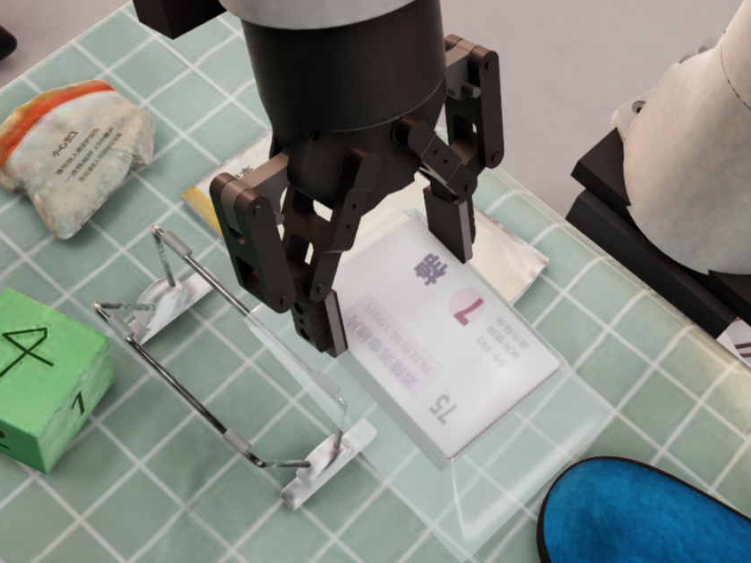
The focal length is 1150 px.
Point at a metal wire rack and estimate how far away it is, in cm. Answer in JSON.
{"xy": [310, 479], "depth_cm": 67.0}
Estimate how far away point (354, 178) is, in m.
0.45
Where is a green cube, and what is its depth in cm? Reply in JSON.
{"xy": [8, 369], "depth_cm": 64.1}
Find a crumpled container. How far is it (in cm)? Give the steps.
Pixel: (96, 129)
Endpoints: (27, 195), (120, 93)
Span in the image = sqrt((120 - 27)^2 + (195 - 93)^2) = 138 px
Physical span: about 9.7 cm
Distance from the camera = focal length * physical span / span in the image = 1150 * 9.7 / 138 = 80.8 cm
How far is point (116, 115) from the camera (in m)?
0.78
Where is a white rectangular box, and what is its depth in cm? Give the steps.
Pixel: (408, 319)
Endpoints: (352, 442), (502, 295)
Span in the image = sqrt((502 - 352)^2 + (442 - 295)^2) = 210 px
Physical span: about 9.8 cm
Distance from the camera = focal length * physical span / span in the image = 1150 * 9.8 / 210 = 53.7 cm
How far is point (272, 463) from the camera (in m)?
0.61
